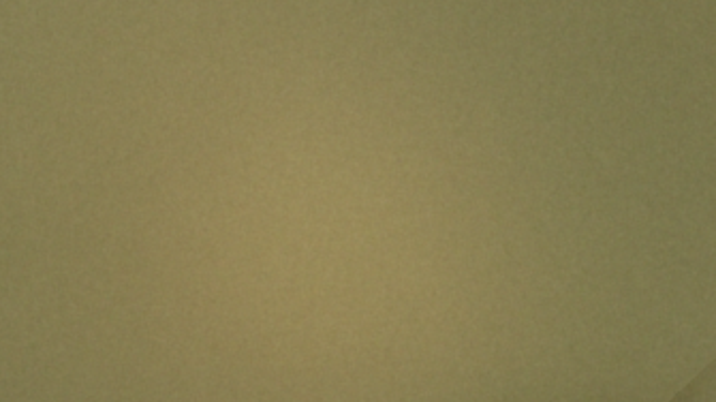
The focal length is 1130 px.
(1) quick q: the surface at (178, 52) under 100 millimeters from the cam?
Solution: No
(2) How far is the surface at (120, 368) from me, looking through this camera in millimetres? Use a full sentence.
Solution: The range from the camera to the surface at (120, 368) is 149 millimeters.
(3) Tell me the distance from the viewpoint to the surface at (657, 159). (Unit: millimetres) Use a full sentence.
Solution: The surface at (657, 159) appears at a camera distance of 162 millimeters.
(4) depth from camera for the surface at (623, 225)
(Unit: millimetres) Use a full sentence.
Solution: The camera sees the surface at (623, 225) at a depth of 159 millimeters.
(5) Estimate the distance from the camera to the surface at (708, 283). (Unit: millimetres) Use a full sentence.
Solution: Looking through the camera, the surface at (708, 283) is about 157 millimeters away.
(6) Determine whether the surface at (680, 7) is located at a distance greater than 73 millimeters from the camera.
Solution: Yes
